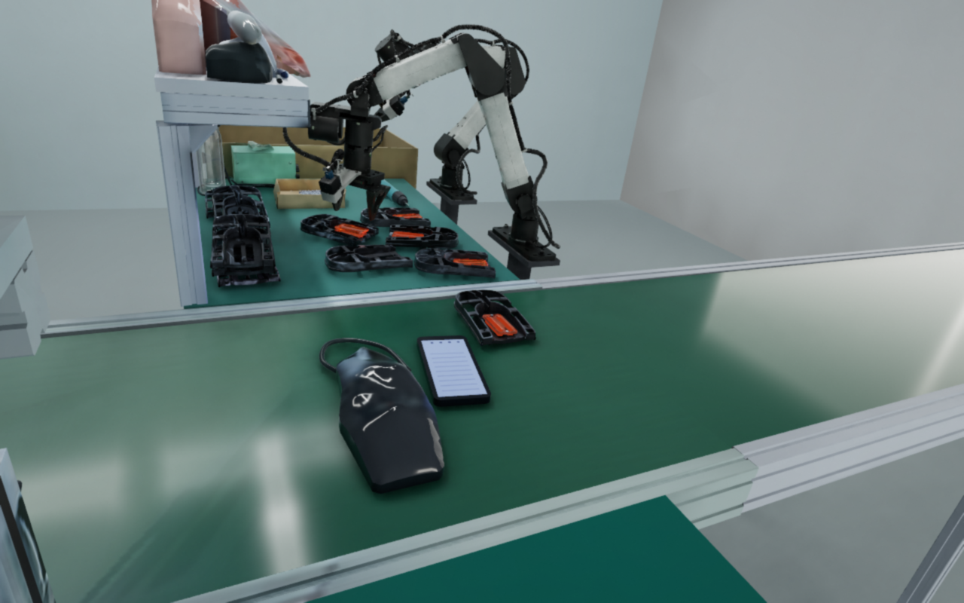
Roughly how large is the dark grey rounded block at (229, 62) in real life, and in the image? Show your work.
Real size ≈ 9.0 cm
Opposite edges: (206, 62), (270, 62)
Size in the image = 270 − 206 = 64 px
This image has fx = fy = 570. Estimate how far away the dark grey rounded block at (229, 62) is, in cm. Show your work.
Depth = focal length × real size / size in the image = 570 × 9.0 / 64 = 80.2 cm
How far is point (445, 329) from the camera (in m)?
0.95
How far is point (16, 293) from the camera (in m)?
0.26
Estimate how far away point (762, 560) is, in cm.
166.8
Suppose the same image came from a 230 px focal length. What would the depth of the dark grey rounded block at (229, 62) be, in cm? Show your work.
Depth = focal length × real size / size in the image = 230 × 9.0 / 64 = 32.3 cm
